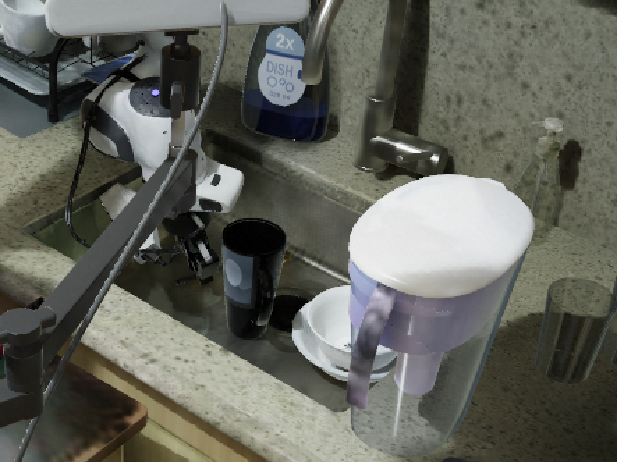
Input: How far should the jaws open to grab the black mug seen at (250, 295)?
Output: I'd say 7.3 cm.
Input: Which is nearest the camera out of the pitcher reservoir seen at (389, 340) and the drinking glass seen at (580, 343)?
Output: The pitcher reservoir sits closer.
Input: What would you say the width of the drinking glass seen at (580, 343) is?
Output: Best guess: 6.8 cm.
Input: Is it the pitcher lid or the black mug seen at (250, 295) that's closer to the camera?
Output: The pitcher lid is closer.
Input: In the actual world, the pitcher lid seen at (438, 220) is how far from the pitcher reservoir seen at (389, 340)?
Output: I'd say 12.5 cm.
